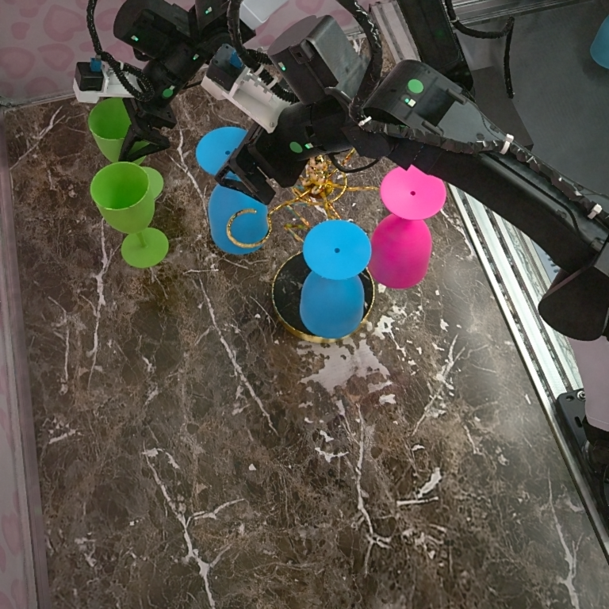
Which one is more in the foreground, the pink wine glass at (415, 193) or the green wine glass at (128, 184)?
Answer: The pink wine glass is the nearer one.
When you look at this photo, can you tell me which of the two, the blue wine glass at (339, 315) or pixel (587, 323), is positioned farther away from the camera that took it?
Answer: The more distant is the blue wine glass at (339, 315).
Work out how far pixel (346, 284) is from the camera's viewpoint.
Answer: Depth: 89.1 cm.
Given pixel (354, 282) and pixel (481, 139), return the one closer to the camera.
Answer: Pixel (481, 139).
